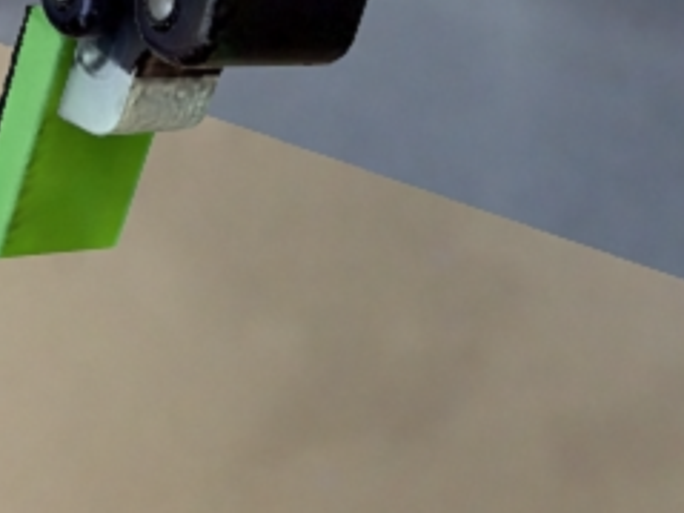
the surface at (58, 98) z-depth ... 16.1 cm.
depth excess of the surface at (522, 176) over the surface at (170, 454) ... 120.4 cm.
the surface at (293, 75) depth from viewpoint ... 167.0 cm.
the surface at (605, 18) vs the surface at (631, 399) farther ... The surface at (605, 18).
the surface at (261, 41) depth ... 14.1 cm.
